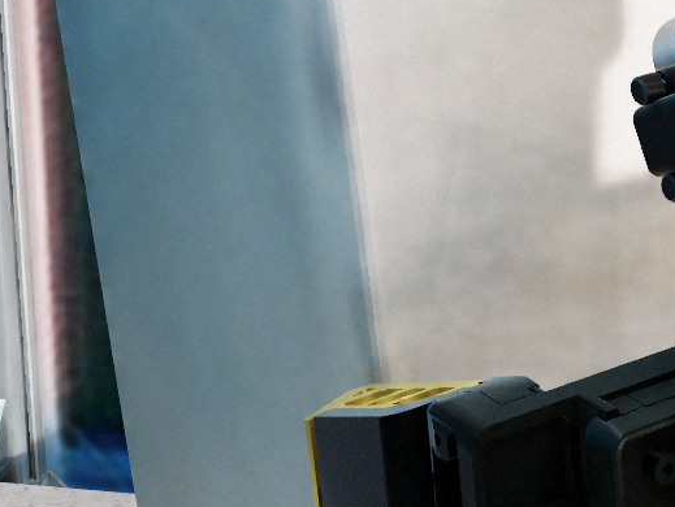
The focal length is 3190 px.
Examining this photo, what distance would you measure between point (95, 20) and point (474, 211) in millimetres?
131

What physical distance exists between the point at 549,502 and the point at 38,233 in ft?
2.050

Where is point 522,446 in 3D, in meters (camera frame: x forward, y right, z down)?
(0.569, 0.033, 0.034)

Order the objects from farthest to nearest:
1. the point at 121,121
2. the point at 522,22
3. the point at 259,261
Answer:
the point at 121,121 → the point at 259,261 → the point at 522,22

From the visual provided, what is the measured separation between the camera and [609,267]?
66.4 centimetres

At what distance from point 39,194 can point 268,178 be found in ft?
1.694

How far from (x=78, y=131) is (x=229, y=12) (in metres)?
0.113

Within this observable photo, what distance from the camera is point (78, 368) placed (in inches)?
47.03

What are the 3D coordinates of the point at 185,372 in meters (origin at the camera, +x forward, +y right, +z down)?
(0.745, -0.035, 0.028)

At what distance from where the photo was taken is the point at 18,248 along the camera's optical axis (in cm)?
116.4

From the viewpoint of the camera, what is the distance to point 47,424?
120.6 centimetres

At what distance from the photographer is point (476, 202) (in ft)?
2.116

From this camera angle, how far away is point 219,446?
738 mm

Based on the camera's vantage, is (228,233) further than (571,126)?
Yes

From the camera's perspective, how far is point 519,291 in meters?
0.656

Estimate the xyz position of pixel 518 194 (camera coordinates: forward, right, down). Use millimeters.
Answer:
(649, 37, -12)

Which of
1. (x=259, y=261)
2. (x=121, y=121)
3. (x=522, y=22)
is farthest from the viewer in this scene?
(x=121, y=121)

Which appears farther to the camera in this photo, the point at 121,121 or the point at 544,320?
the point at 121,121

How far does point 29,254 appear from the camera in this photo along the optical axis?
1.170m

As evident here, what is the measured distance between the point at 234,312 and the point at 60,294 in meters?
0.487

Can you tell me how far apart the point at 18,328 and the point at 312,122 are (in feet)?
1.815

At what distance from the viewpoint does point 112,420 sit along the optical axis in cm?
119.8

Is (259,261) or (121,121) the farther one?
(121,121)
